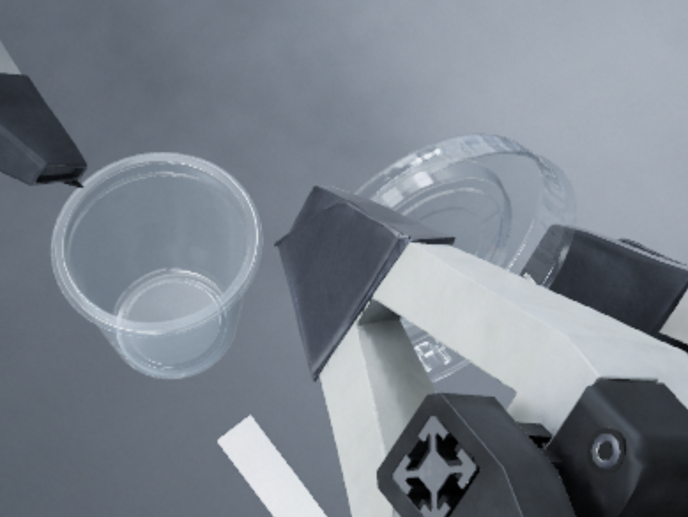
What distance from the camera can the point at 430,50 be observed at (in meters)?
0.74

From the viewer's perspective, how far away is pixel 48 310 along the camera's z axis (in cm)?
71.7

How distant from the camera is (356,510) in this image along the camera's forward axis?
1.469ft

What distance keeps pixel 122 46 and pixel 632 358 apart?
0.35 metres

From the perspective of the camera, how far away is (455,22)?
2.455 ft

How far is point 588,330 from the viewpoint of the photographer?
42.4 centimetres

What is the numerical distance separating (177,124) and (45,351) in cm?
6.2

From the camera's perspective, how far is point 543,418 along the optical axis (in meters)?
0.42

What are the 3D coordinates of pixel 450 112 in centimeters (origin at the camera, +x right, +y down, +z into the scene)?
(2.3, -3.2, 73.6)

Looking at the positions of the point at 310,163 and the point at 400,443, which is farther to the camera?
the point at 310,163

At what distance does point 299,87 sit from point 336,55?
0.038 feet

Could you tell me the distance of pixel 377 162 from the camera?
2.399ft

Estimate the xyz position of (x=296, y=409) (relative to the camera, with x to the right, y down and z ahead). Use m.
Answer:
(-0.010, 0.032, 0.702)

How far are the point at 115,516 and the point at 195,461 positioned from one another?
0.02 m

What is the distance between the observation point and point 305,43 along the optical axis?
29.44 inches

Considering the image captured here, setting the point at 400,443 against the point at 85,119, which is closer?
the point at 400,443
